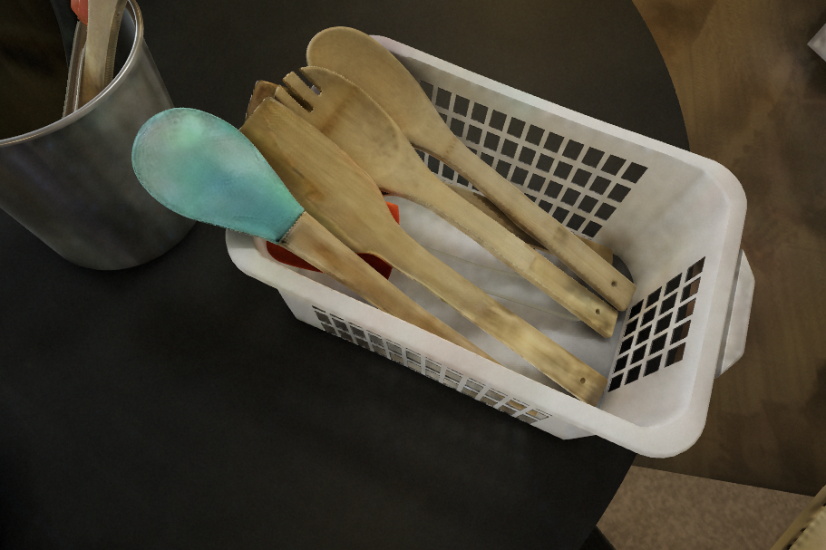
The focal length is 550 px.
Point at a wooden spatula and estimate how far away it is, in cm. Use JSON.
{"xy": [346, 204], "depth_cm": 33.0}
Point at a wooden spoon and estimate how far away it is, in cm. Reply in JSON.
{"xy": [383, 83], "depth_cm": 37.3}
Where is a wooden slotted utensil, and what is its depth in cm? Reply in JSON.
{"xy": [383, 139], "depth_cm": 35.3}
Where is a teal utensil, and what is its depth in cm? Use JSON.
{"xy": [213, 169], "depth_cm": 29.3}
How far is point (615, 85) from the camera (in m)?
0.54
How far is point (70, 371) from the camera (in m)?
0.38
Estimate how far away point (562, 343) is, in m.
0.41
